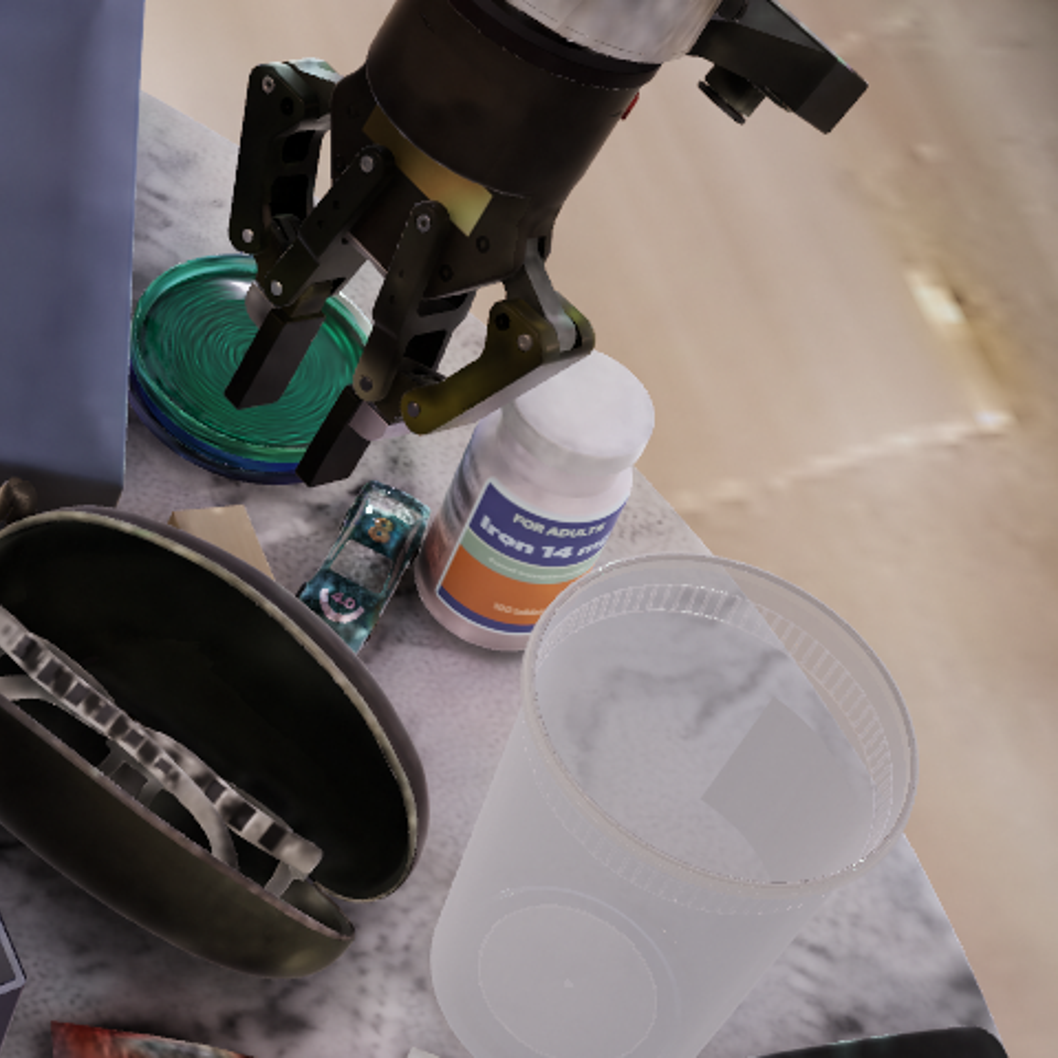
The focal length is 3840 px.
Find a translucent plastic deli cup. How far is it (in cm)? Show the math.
Pixel: (679, 790)
Opposite edges: (495, 773), (844, 885)
Span in pixels = √((844 - 495)² + (885 - 773)²) = 367 px
Actual span ≈ 10.6 cm
Distance from the camera = focal length × actual span / span in pixels = 3840 × 10.6 / 367 = 110.9 cm
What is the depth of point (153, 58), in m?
2.509
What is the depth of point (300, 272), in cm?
116.4
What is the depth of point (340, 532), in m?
1.245
